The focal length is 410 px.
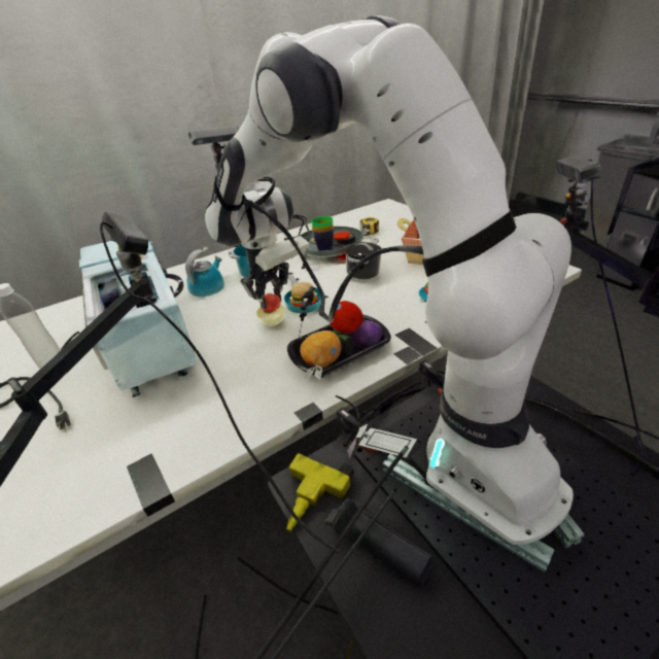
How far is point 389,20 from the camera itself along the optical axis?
0.50 meters

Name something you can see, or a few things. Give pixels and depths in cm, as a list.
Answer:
- teal kettle (198, 284): 126.6 cm
- bottle (16, 317): 93.4 cm
- purple plush toy (357, 338): 98.4 cm

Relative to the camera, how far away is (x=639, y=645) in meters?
0.49

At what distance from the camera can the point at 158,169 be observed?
1.70m

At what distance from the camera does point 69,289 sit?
5.676 feet

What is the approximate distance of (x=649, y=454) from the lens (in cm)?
71.5

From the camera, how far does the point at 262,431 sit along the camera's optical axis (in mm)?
832

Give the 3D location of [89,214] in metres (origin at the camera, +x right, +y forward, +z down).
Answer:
(-0.970, 1.641, -0.463)

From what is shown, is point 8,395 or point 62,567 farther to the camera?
point 8,395

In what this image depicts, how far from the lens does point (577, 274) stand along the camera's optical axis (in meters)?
1.25

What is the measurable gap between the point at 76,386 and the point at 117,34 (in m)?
1.26

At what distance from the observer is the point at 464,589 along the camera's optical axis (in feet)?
1.87

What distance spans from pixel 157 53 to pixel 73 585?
190.5 cm

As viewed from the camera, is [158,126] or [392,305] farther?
[158,126]

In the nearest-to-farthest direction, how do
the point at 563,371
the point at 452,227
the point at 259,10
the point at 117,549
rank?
the point at 452,227, the point at 117,549, the point at 259,10, the point at 563,371

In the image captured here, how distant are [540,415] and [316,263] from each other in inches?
34.02

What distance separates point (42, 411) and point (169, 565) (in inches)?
42.73

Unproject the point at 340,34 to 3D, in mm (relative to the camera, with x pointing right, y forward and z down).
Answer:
(12, 461, -335)
